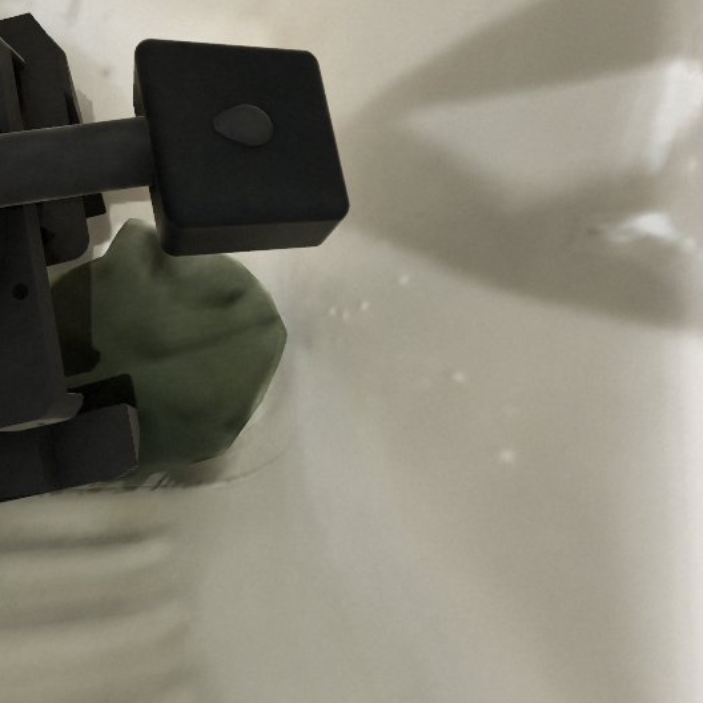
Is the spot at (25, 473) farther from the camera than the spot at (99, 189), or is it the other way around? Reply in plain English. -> My answer is the spot at (25, 473).
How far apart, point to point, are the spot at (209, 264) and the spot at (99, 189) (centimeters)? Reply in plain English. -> It's about 13.0 cm.
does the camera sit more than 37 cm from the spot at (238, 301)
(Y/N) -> N
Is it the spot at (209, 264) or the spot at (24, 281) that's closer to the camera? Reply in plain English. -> I'd say the spot at (24, 281).
